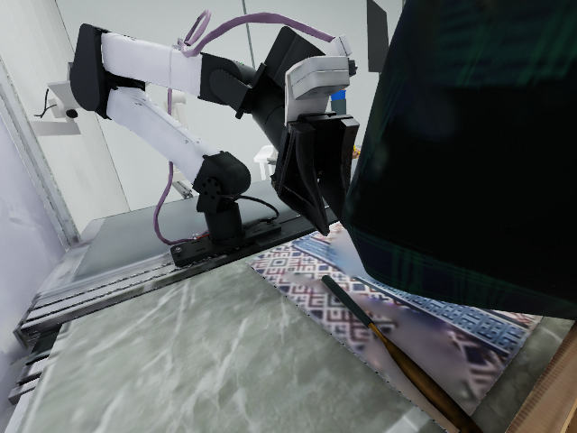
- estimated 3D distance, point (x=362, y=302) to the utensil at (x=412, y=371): 3.5 inches.
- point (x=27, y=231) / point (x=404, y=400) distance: 24.1 inches.
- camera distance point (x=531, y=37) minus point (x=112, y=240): -18.2 inches.
